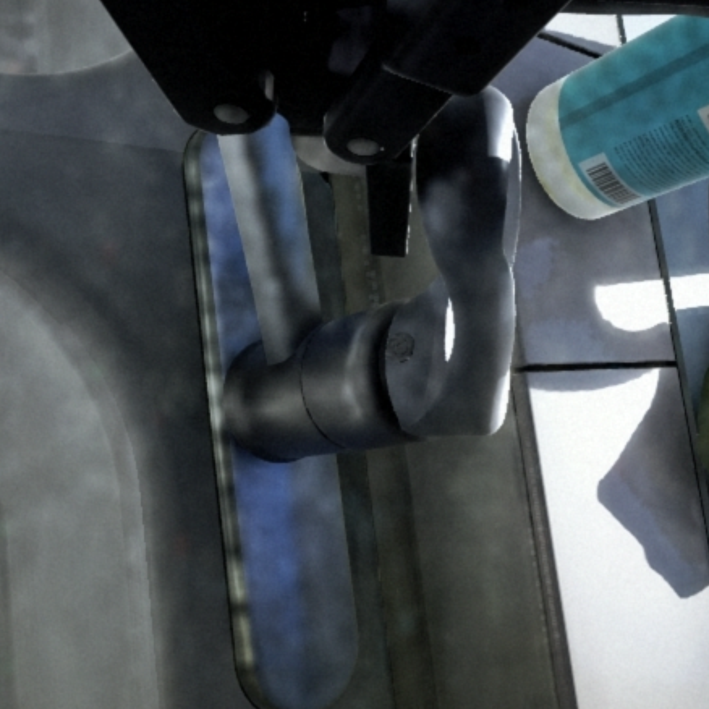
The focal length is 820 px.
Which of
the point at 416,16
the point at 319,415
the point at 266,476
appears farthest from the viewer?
the point at 266,476

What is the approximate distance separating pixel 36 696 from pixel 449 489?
0.786 feet

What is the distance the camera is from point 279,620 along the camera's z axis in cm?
32.1

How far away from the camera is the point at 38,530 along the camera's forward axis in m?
0.410

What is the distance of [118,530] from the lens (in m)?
0.318

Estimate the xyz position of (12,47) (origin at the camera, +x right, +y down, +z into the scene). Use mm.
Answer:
(-236, -212, 572)

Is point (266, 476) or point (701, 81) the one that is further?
point (266, 476)

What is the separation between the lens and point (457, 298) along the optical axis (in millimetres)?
158

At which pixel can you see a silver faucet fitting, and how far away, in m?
(462, 353), 0.188 m

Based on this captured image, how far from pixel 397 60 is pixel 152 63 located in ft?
0.104

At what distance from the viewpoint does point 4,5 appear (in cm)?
57.4

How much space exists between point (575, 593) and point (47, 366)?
22.7 cm

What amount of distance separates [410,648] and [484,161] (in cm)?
28.8

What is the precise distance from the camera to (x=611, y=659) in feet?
1.050

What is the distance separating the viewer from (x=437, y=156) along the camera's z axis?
13.3 centimetres

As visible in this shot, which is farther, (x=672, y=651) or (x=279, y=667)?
(x=672, y=651)

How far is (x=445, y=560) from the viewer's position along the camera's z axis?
35.6 cm

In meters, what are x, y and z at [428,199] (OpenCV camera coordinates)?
(0.012, -0.026, 0.136)
